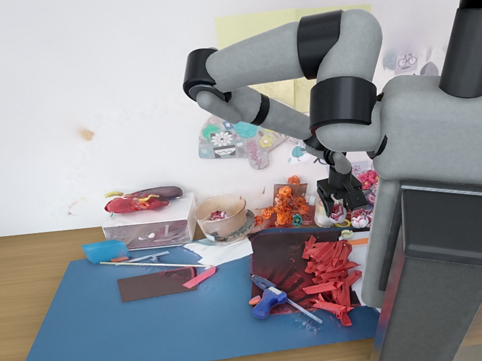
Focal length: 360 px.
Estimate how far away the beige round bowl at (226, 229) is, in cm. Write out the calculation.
True size: about 15.6 cm
Edges: (193, 215), (245, 215)
Size in pixels = 245 - 193 = 52 px
Depth = focal length * true size / size in pixels = 360 * 15.6 / 52 = 108.0 cm
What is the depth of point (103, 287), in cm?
100.0
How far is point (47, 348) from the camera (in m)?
0.859
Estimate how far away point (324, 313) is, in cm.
87.1
